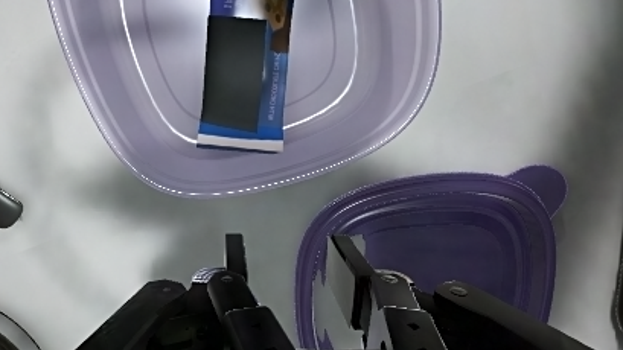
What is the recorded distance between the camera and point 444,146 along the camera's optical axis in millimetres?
271

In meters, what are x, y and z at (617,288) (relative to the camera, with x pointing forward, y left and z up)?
(0.323, -0.197, -0.079)

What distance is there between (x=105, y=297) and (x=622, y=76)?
13.81 inches

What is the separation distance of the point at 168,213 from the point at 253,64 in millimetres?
109

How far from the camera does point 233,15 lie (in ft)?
0.678

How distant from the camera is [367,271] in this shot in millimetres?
141

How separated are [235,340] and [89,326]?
22.2cm

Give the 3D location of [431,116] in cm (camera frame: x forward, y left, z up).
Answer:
(26.5, -6.6, 3.5)

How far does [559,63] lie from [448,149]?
3.02 inches

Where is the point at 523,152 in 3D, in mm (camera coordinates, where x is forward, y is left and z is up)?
(284, -122, 12)

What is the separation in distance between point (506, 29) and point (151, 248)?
9.92 inches

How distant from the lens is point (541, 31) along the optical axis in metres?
0.267

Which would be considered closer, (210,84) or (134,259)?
(210,84)

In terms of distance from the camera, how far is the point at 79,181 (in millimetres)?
223

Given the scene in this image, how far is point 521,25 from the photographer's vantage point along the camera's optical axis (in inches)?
10.39

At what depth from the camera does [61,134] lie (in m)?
0.215

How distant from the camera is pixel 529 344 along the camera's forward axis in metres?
0.110

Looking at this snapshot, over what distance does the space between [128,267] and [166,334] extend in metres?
0.162

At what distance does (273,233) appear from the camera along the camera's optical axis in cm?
26.0
